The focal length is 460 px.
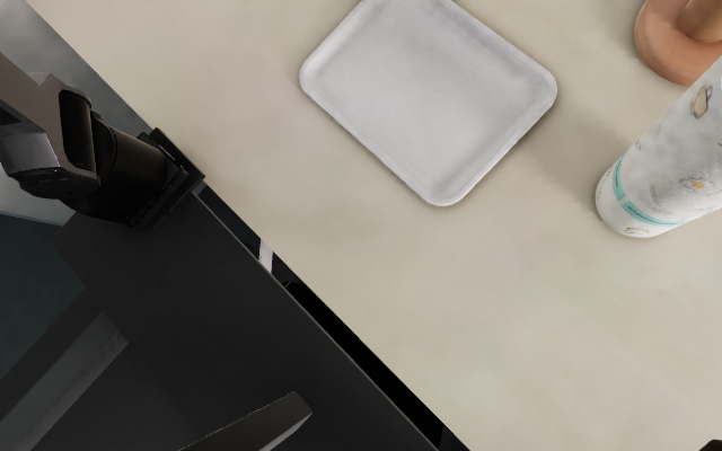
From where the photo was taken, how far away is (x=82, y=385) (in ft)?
1.90

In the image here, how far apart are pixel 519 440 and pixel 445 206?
0.25m

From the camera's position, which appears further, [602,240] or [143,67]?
[143,67]

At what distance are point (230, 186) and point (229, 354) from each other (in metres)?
0.20

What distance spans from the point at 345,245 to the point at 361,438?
0.20 metres

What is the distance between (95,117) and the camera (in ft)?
1.50

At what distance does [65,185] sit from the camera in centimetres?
41.8

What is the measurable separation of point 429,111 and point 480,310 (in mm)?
235

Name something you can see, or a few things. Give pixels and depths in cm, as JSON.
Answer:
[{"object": "white tray", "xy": [417, 73], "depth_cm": 54.7}]

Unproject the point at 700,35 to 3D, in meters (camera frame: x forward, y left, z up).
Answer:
(0.459, -0.340, 0.190)

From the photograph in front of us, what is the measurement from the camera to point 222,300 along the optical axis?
52.3 cm

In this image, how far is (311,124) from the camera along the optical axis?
0.57 meters

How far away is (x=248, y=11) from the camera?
617 mm

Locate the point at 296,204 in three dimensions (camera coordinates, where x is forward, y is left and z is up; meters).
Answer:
(0.555, 0.079, 0.025)

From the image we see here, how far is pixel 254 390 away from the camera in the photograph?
49.7 cm

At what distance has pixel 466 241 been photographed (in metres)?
0.51

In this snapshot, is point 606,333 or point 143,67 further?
point 143,67

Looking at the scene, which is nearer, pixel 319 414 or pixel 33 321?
pixel 319 414
